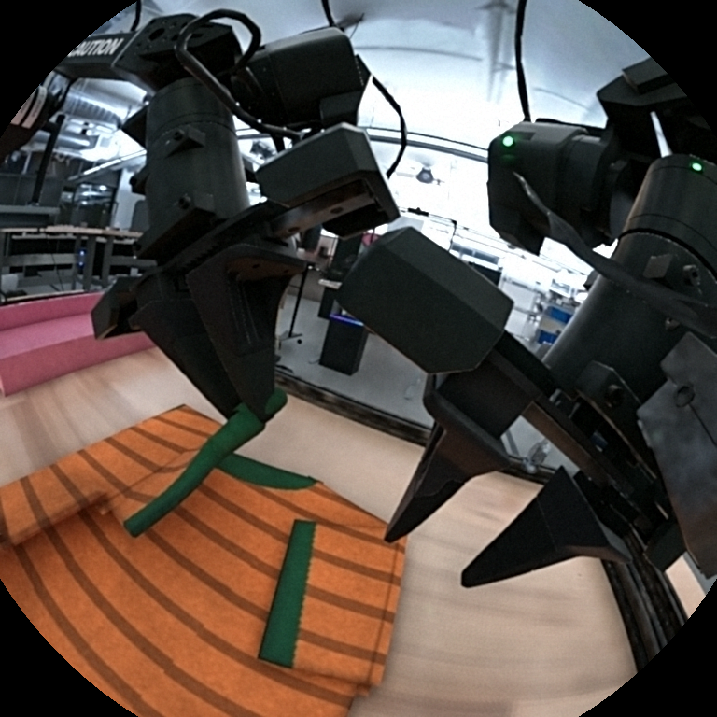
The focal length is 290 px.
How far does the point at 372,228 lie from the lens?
13.0 centimetres

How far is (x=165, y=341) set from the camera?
11.2 centimetres

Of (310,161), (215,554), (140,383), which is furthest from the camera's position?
(140,383)

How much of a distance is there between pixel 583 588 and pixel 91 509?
34.9cm

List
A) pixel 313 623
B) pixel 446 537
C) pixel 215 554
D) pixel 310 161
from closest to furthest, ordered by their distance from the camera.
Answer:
pixel 310 161, pixel 313 623, pixel 215 554, pixel 446 537

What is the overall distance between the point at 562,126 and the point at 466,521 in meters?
0.275

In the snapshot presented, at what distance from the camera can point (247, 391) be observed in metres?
0.118

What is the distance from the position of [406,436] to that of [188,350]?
250mm

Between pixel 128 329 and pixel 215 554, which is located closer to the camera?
pixel 215 554

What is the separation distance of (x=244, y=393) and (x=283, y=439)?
0.150m

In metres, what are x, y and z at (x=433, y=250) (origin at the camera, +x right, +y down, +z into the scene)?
(0.018, -0.026, 0.065)

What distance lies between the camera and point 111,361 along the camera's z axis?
0.266 metres

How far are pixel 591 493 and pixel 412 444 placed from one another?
229 mm

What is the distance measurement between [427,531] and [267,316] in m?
0.184

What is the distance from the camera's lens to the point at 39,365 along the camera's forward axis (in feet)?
0.536

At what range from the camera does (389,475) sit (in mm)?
245

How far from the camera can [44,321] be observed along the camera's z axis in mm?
266

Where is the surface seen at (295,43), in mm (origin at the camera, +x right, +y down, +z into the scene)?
(-33, -163, 83)

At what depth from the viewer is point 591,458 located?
0.077 metres

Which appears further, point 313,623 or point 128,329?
point 128,329

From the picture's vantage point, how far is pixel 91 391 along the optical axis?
0.203 m

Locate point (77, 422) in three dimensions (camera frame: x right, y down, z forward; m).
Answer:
(-0.238, 0.054, 0.159)

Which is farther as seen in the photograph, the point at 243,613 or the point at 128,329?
the point at 128,329
